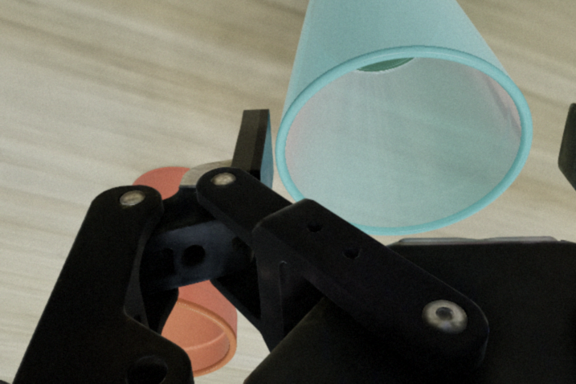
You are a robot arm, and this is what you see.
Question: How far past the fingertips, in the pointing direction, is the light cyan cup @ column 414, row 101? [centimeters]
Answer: The forward distance from the fingertips along the approach axis to the light cyan cup @ column 414, row 101 is 4.8 cm.

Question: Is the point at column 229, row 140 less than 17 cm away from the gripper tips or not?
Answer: Yes

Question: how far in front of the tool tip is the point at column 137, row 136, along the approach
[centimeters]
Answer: Looking down the gripper's axis, the fingertips are behind the point at column 137, row 136 by 8.3 cm.

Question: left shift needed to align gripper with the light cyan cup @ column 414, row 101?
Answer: No

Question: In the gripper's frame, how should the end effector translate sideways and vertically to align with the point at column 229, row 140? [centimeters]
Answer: In the tool frame, pointing the fingers straight at the point at column 229, row 140 calls for a shift of 7.1 cm to the left and 5.1 cm down.

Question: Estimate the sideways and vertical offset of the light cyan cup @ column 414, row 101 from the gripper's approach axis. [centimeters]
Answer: The in-plane displacement from the gripper axis to the light cyan cup @ column 414, row 101 amounts to 1.1 cm to the right and 1.4 cm down.

